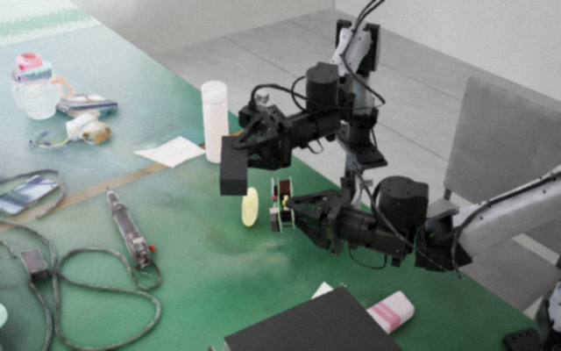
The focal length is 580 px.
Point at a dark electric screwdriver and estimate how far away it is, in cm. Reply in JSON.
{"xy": [133, 239], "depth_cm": 122.3}
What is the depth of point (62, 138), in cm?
161.6
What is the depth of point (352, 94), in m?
1.08
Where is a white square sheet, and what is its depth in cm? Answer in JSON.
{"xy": [182, 154], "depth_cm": 156.1}
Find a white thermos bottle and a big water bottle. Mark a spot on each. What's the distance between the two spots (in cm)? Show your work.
White thermos bottle: pixel (213, 137), depth ~ 148.7 cm
Big water bottle: pixel (34, 73), depth ~ 160.9 cm
Gap across the image ~ 54.3 cm
Depth gap = 160.9 - 148.7 = 12.2 cm
Distance = sqrt(gap across the image**2 + depth gap**2) = sqrt(54.3**2 + 12.2**2) = 55.7 cm
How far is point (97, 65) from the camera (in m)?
2.01
